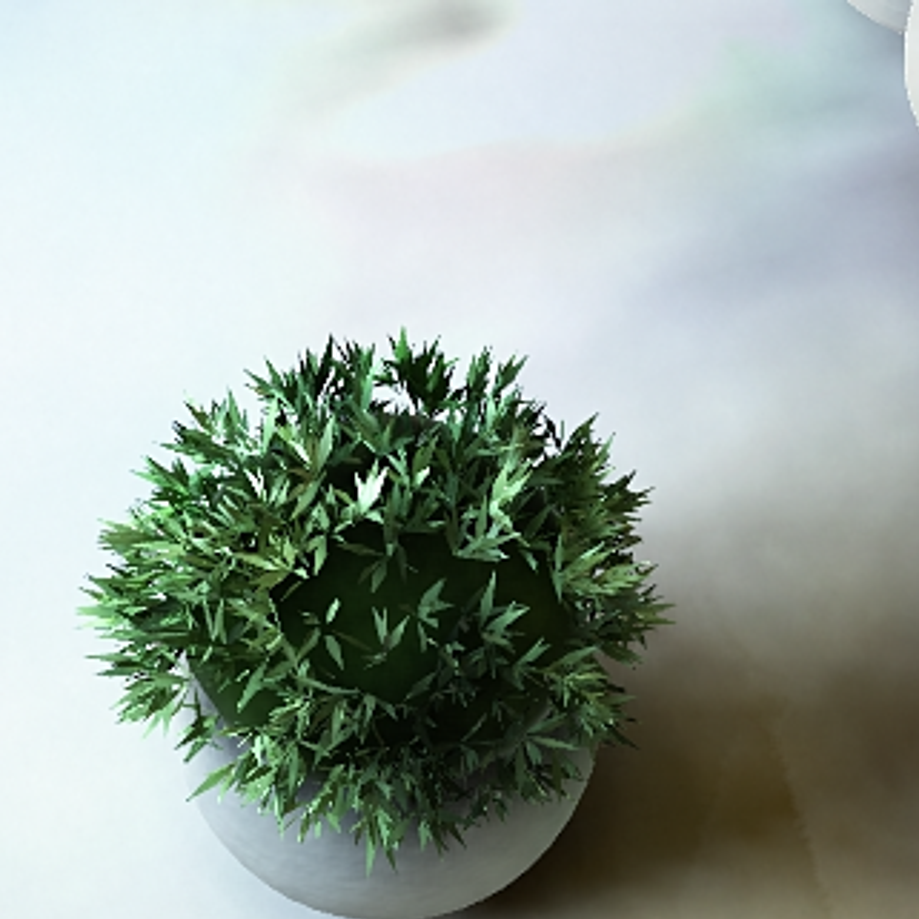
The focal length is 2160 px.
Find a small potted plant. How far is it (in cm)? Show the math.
Location: (393, 725)
Edges: (182, 423), (583, 787)
Apparent size = sqrt((583 - 182)^2 + (787 - 423)^2) = 542 px
True size ≈ 10.4 cm
Distance = focal length * true size / apparent size = 2160 * 10.4 / 542 = 41.4 cm
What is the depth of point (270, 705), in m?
0.397
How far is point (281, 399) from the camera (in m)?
0.417
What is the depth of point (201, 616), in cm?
40.6
